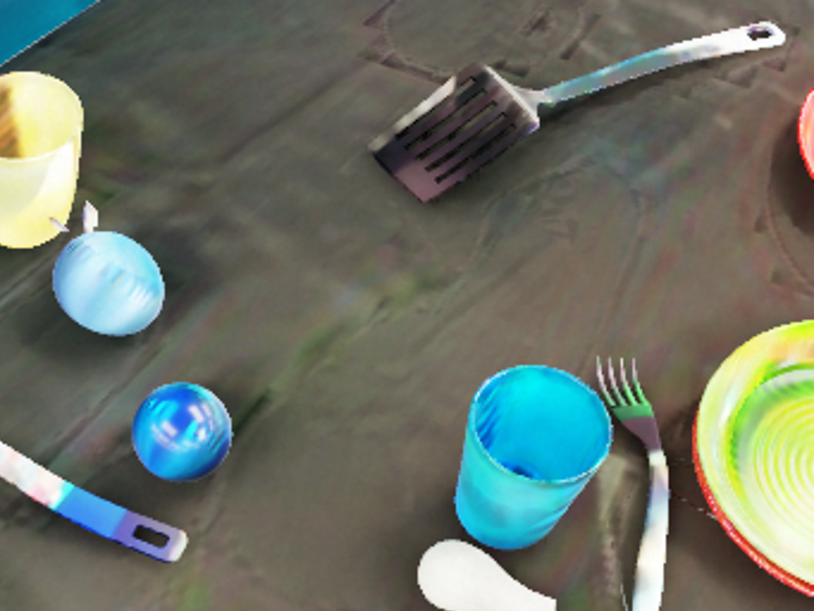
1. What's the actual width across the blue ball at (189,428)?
Roughly 5.6 cm
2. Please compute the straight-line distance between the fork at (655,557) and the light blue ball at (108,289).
Roughly 34.8 cm
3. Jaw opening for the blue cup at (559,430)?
Roughly 7.0 cm
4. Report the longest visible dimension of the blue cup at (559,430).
Roughly 10.3 cm
